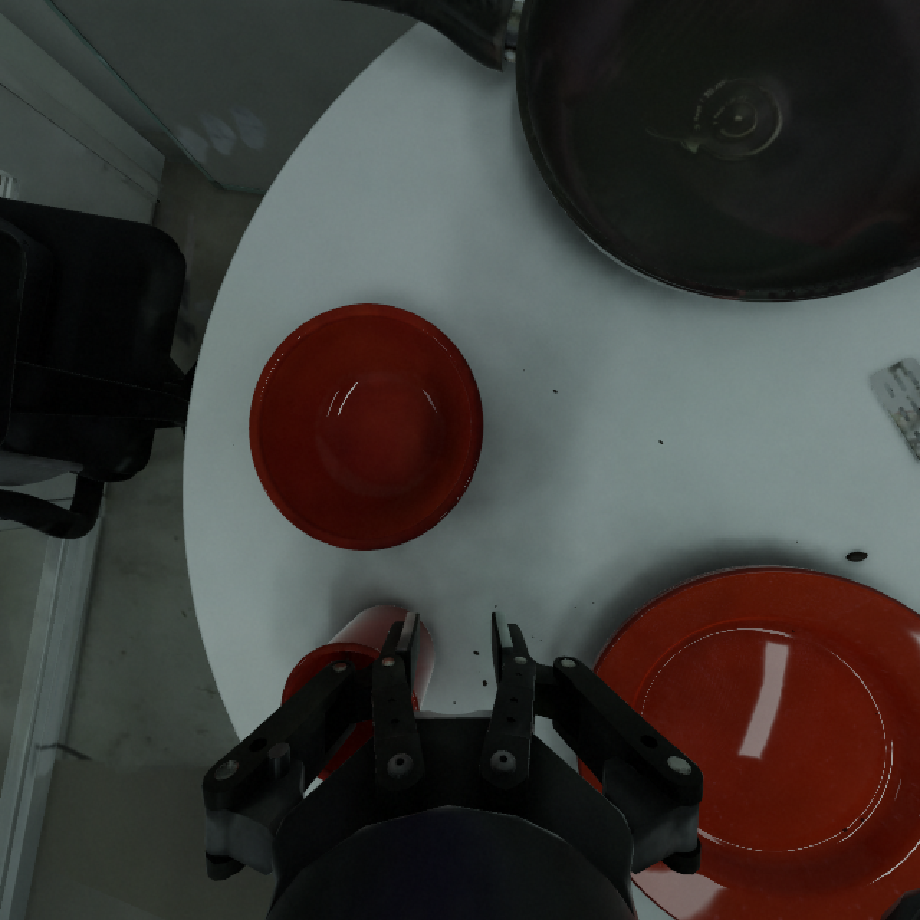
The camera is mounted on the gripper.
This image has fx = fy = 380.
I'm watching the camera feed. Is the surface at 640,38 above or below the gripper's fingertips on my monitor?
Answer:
In the frame, the surface at 640,38 is above the gripper's fingertips.
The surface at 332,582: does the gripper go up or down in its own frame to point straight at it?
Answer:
In the gripper's own frame, the vertical direction toward the surface at 332,582 is down.
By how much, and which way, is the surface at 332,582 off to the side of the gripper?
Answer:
Best guess: 10.6 centimeters to the left.
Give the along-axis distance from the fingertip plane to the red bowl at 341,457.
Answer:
Approx. 12.2 centimeters.
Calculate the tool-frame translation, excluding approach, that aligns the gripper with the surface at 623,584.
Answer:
Aligning the claw with the surface at 623,584 in the gripper's frame takes 12.8 centimeters to the right and 1.5 centimeters down.
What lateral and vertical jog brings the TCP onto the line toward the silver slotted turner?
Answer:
That's 31.3 centimeters to the right and 14.8 centimeters up.
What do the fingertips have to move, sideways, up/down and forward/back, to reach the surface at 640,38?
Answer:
Estimate: 13.7 centimeters to the right, 39.7 centimeters up and 11.5 centimeters forward.
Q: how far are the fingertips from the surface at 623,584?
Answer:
approx 15.8 centimeters
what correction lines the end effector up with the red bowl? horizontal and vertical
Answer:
Move the gripper 9.6 centimeters to the left and 8.1 centimeters up.
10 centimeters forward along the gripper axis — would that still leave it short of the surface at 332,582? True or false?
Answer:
True.
